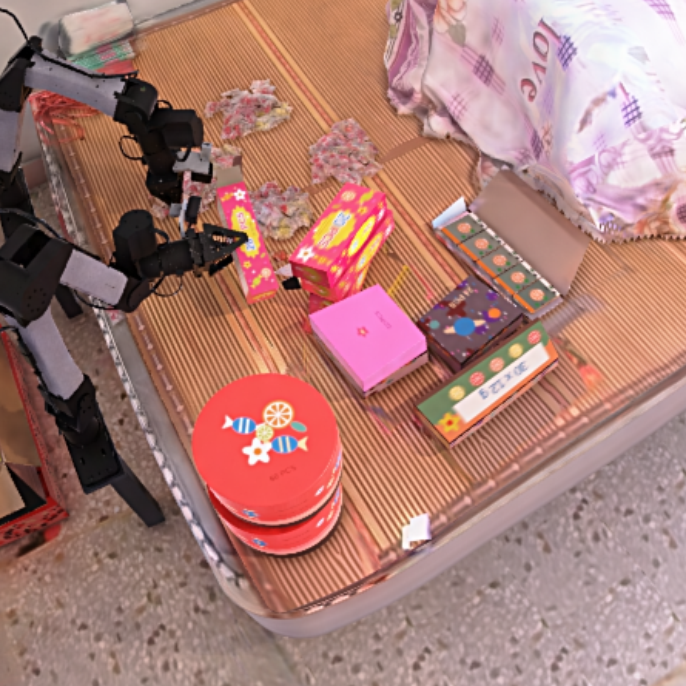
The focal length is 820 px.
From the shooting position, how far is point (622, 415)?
1.323 m

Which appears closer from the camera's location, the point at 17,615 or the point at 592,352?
the point at 592,352

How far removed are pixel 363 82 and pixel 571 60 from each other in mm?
615

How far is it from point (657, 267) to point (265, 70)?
1020mm

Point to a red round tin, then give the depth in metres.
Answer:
[287, 477], 1.065 metres

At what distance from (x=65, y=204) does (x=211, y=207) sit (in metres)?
0.336

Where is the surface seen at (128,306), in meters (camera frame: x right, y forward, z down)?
(-0.351, 1.320, -0.053)

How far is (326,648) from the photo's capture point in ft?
5.189

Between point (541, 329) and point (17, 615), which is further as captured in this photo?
point (17, 615)

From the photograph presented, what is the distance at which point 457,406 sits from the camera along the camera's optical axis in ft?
4.254

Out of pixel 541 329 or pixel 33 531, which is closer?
pixel 541 329

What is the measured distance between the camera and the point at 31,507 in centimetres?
164.6

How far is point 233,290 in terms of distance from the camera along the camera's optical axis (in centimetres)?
152.0

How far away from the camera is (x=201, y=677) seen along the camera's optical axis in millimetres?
1569

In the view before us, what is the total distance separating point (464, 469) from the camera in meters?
1.308

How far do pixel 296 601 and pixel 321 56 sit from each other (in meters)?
1.266

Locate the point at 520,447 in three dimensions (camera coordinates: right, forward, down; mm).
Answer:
(284, 1315, 175)

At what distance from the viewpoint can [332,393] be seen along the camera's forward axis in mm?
1406
